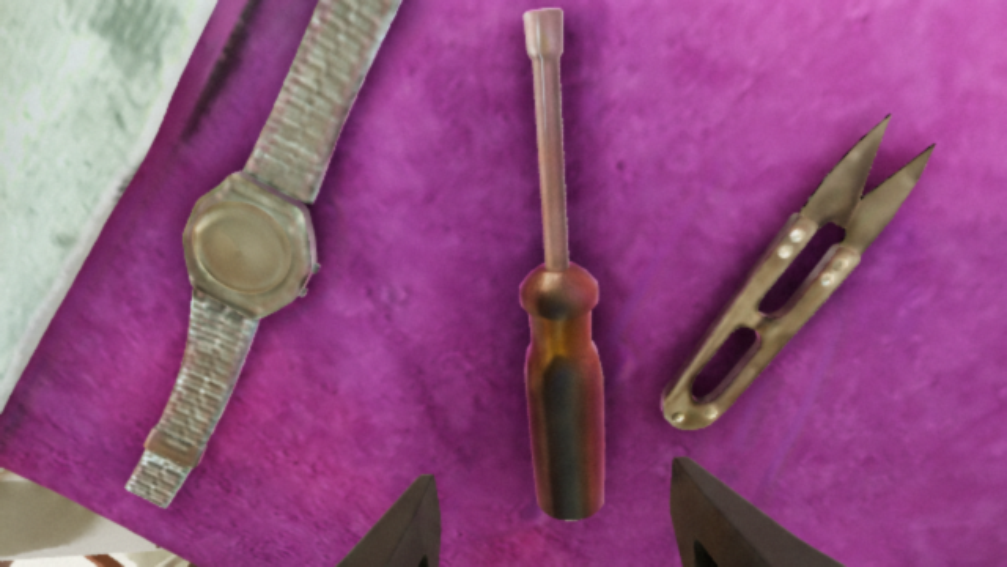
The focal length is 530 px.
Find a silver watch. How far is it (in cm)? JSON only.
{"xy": [243, 241], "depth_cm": 13.4}
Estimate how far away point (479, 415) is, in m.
0.164
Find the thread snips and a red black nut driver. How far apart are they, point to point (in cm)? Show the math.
Thread snips: at (790, 318), depth ≈ 14.2 cm
Red black nut driver: at (567, 408), depth ≈ 13.5 cm
Difference in the image plane ≈ 6.5 cm
Depth difference = 14.2 - 13.5 = 0.7 cm
Total distance = √(difference in the image plane² + depth difference²) = √(6.5² + 0.7²) = 6.5 cm
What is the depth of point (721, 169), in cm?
13.4
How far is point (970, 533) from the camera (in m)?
0.176
